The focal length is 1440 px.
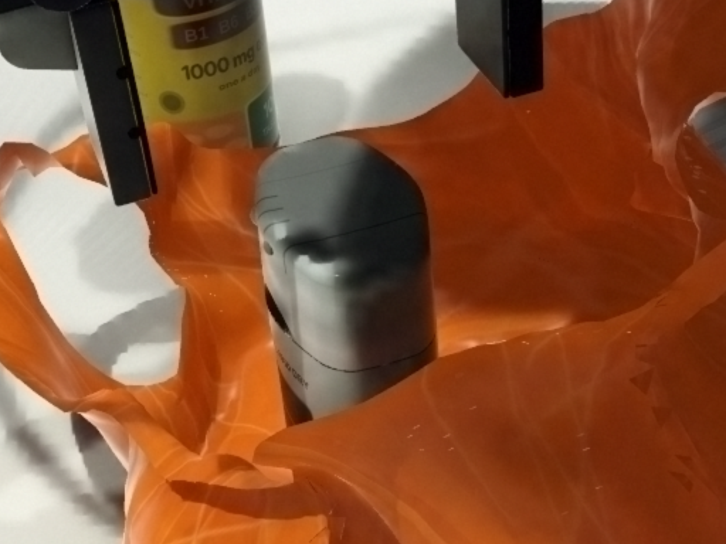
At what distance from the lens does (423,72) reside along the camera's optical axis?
1.719 feet

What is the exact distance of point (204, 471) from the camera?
0.282m

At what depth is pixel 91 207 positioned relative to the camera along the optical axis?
473mm

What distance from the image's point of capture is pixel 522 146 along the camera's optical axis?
392mm

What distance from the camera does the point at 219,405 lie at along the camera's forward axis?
15.39 inches

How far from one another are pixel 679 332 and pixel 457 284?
0.174 m

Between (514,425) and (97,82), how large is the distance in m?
0.086

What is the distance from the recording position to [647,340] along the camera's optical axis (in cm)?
23.0

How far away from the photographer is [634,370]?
0.233 meters

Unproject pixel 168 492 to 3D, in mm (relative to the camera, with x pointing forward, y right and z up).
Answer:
(301, -40, -45)

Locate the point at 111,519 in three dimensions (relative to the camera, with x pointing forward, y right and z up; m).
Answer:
(0.366, -0.063, -0.062)

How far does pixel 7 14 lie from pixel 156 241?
185mm

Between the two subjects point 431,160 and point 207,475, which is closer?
point 207,475

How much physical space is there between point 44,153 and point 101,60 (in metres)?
0.156

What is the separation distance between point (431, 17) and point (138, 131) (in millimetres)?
346

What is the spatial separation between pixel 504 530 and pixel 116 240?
9.67 inches

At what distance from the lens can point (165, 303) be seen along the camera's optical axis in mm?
431

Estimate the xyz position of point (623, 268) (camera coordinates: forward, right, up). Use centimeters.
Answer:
(41.2, 7.4, 0.1)

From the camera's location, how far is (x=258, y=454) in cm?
24.2
